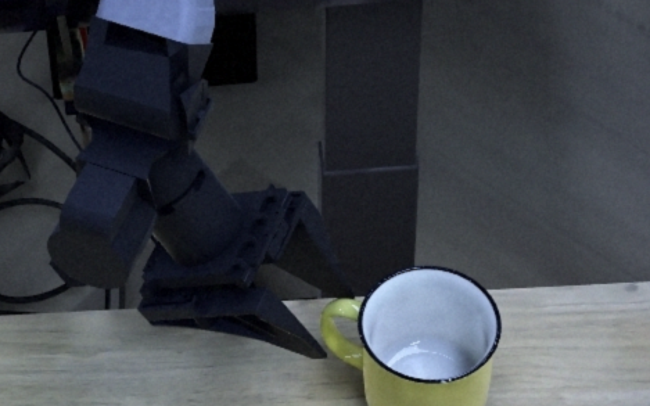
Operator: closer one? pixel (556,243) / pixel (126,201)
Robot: Pixel (126,201)
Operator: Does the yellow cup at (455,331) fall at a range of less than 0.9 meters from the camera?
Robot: No
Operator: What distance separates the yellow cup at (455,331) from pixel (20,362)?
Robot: 0.30 meters
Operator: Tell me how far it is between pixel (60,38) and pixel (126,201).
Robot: 0.34 meters
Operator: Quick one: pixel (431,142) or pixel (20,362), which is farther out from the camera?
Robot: Pixel (431,142)
